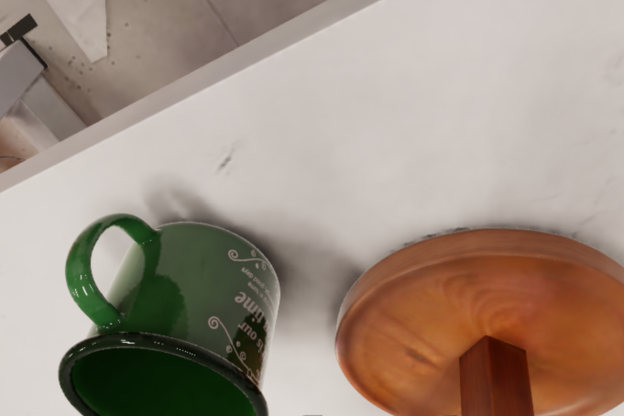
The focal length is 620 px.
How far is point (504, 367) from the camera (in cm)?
28.1
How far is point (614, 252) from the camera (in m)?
0.265
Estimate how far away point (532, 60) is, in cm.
21.0
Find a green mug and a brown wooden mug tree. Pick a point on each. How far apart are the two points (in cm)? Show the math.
Green mug: pixel (147, 380), depth ≈ 31.1 cm
Brown wooden mug tree: pixel (535, 369), depth ≈ 30.3 cm
Offset in the image plane ≈ 19.3 cm
Depth offset = 31.1 - 30.3 = 0.8 cm
Distance = √(offset in the image plane² + depth offset²) = √(19.3² + 0.8²) = 19.3 cm
